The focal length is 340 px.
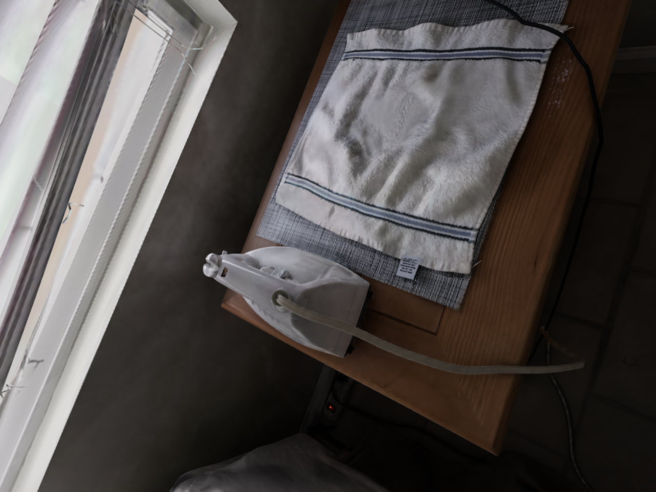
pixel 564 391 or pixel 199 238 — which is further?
pixel 564 391

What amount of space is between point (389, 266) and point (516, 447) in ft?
2.288

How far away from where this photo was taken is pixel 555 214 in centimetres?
34.3

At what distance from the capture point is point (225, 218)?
62.3 cm

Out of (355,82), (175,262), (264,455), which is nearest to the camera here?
(355,82)

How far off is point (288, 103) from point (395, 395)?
55.6 centimetres

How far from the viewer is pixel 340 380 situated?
102.1cm

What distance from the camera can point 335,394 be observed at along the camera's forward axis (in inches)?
41.09

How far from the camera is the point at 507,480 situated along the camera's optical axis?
2.352 feet

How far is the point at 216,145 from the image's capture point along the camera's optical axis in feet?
1.880

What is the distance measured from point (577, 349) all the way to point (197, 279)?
0.854 metres

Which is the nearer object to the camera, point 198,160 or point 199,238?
point 198,160

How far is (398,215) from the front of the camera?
0.427 meters

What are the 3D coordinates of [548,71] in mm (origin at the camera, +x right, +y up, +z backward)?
(247, 196, -384)

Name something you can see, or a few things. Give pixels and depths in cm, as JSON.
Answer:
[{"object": "iron cord", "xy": [305, 314], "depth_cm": 27.4}, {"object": "white cloth towel", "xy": [423, 101], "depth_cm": 45.5}, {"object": "power strip", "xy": [331, 412], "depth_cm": 103.4}]

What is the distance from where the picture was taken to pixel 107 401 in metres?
0.535

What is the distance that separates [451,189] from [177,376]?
0.567 metres

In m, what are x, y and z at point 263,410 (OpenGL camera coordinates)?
(-0.161, -0.412, -0.858)
